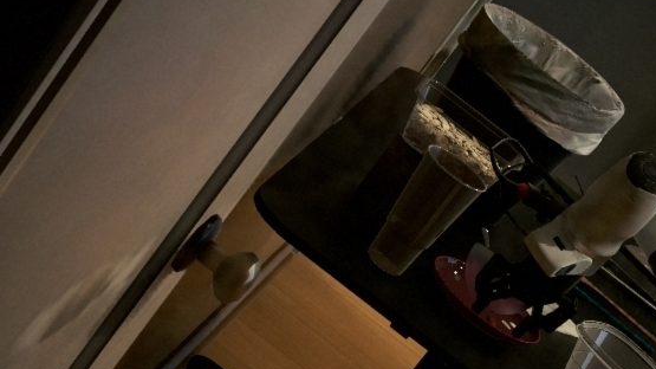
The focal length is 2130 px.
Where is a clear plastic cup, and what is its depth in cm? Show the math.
Pixel: (435, 182)
Endpoints: (369, 256), (464, 161)
Apparent size = √((464 - 369)² + (256 - 161)²) = 134 px
Physical size ≈ 18.6 cm
Distance = focal length × physical size / apparent size = 2130 × 18.6 / 134 = 295.7 cm
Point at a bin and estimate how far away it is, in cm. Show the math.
Pixel: (527, 51)
Endpoints: (473, 19), (605, 134)
Apparent size = √((605 - 473)² + (134 - 19)²) = 175 px
Physical size ≈ 27.4 cm
Distance = focal length × physical size / apparent size = 2130 × 27.4 / 175 = 333.5 cm
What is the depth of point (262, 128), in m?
1.916
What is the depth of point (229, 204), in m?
2.021
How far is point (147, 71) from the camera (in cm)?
148.6
